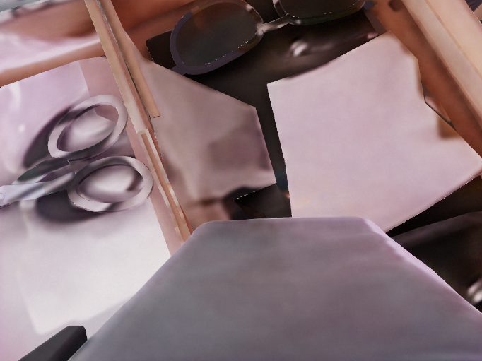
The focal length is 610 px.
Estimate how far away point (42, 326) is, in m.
0.299
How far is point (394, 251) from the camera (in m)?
0.159
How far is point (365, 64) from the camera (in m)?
0.351
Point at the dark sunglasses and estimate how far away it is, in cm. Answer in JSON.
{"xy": [189, 40], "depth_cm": 36.2}
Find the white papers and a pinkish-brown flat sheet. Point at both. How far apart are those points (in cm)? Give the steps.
White papers: pixel (338, 126), depth: about 33.4 cm
Pinkish-brown flat sheet: pixel (192, 130), depth: about 31.6 cm
Gap in the image plane: about 7.8 cm
Depth gap = 33.4 - 31.6 = 1.8 cm
Distance = sqrt(gap in the image plane^2 + depth gap^2) = sqrt(7.8^2 + 1.8^2) = 8.0 cm
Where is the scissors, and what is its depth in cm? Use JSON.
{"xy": [61, 159], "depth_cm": 31.9}
